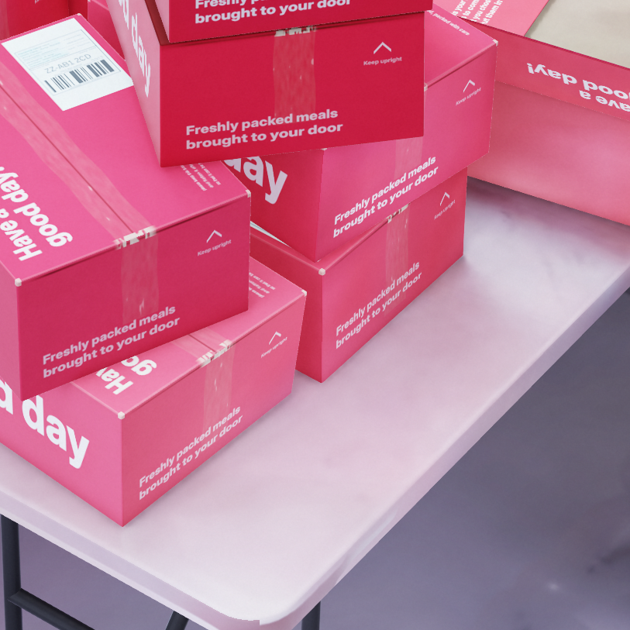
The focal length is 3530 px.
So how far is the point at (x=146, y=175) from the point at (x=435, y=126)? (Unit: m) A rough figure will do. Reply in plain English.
The straight-line distance between the point at (x=146, y=175) and the point at (x=435, y=126) is 0.4 meters.
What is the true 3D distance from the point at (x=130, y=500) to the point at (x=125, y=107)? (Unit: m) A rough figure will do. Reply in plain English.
In the real scene, the point at (x=130, y=500) and the point at (x=125, y=107) are separated by 0.5 meters, point to point.
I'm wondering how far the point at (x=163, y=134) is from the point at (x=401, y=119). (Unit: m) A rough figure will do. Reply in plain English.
A string stretched from the point at (x=401, y=119) to the point at (x=163, y=134) would measure 0.3 meters.
